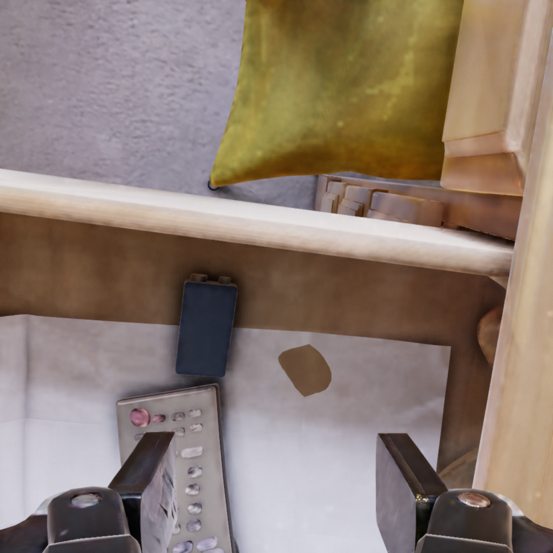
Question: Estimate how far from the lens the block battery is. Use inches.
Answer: The distance from the camera to the block battery is 12.2 inches.

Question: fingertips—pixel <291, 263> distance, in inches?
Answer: From the fingertips, the distance to pixel <291, 263> comes to 7.0 inches.

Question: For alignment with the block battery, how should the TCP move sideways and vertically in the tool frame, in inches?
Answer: The lateral and vertical move bringing the gripper in line with the block battery is 1.4 inches to the left and 0.7 inches up.

